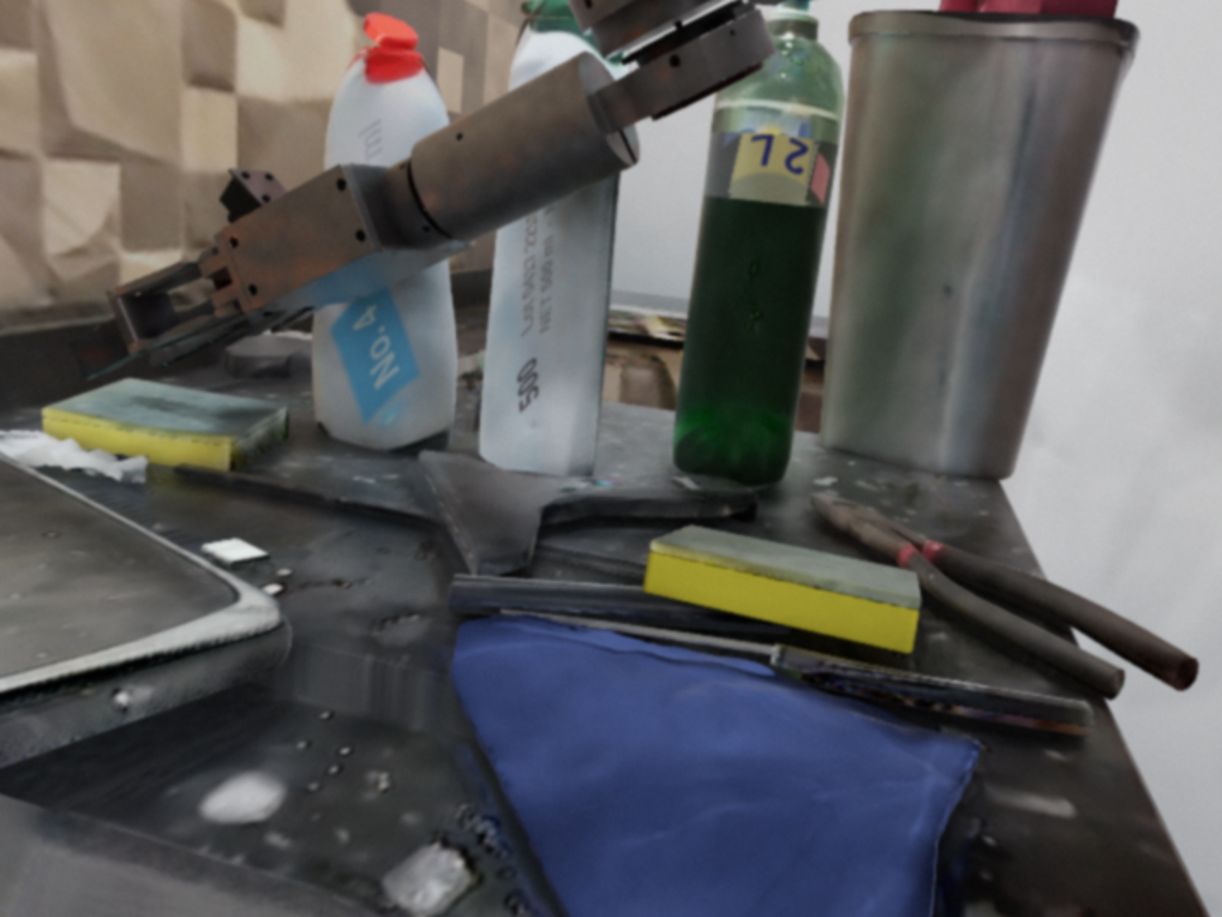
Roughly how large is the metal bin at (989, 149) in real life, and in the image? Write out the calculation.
True size ≈ 29.3 cm
Edge pixels: (963, 476), (996, 12)
Apparent size = √((996 - 963)² + (476 - 12)²) = 465 px
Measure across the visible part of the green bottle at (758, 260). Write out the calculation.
True size ≈ 7.2 cm
Edge pixels: (695, 252), (818, 269)
Apparent size = √((818 - 695)² + (269 - 252)²) = 124 px
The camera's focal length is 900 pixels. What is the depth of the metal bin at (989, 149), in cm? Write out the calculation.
Distance from the camera = focal length · true size / apparent size = 900 · 29.3 / 465 = 56.7 cm
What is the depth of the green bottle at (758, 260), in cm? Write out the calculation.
Distance from the camera = focal length · true size / apparent size = 900 · 7.2 / 124 = 52.3 cm
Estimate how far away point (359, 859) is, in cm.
25.3
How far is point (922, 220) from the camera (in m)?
0.587
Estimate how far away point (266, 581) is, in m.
0.363
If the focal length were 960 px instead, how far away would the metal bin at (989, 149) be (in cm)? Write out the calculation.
Distance from the camera = focal length · true size / apparent size = 960 · 29.3 / 465 = 60.5 cm
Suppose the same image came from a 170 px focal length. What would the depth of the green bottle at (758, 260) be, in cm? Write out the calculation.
Distance from the camera = focal length · true size / apparent size = 170 · 7.2 / 124 = 9.9 cm
